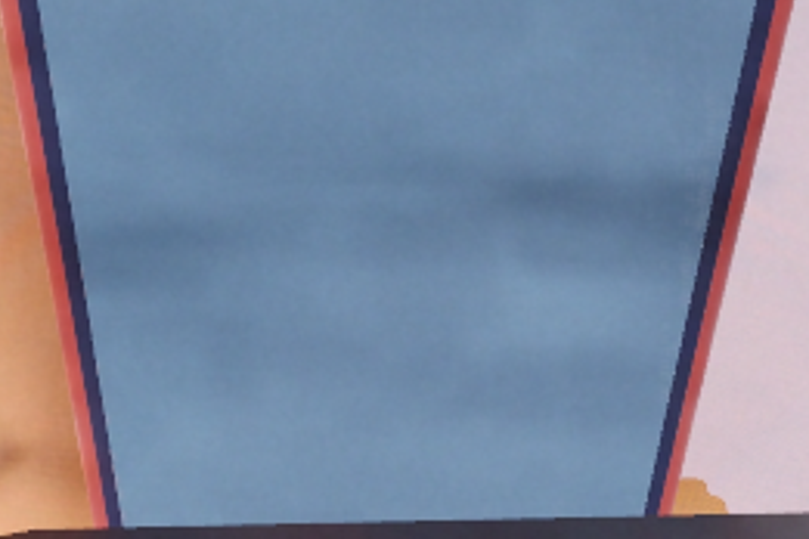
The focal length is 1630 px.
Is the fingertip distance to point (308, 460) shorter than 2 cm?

no

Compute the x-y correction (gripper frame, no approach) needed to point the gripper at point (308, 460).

left by 1.0 cm, then down by 3.1 cm

